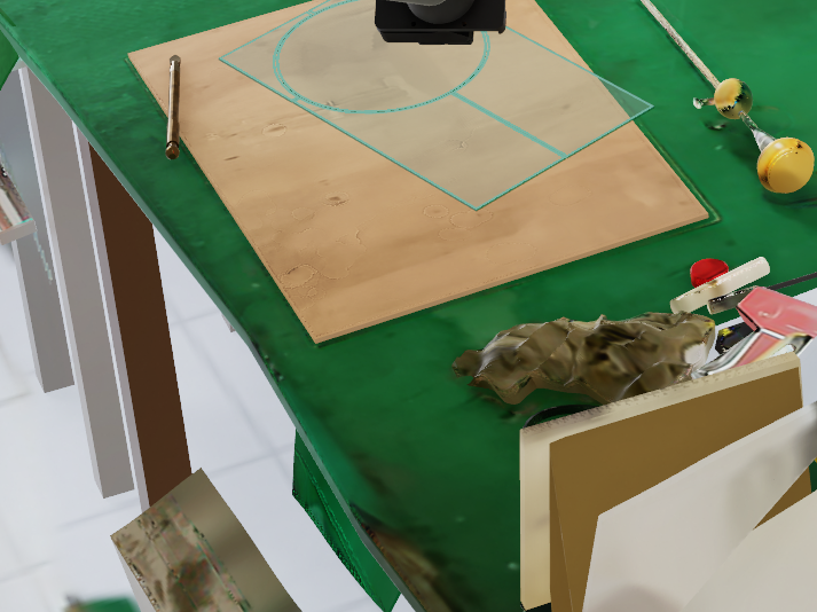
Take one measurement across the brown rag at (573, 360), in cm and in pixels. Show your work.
Real span ≈ 19.8 cm
Endpoints: (452, 366), (709, 354)
Span in pixels = √((709 − 452)² + (366 − 354)²) = 257 px
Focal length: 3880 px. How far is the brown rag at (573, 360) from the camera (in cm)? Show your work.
Depth = focal length × real span ÷ span in pixels = 3880 × 19.8 ÷ 257 = 298.9 cm
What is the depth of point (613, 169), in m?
3.18
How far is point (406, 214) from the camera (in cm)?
314.7
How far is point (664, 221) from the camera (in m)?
3.12
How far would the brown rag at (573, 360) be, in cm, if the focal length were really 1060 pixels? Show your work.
Depth = focal length × real span ÷ span in pixels = 1060 × 19.8 ÷ 257 = 81.7 cm
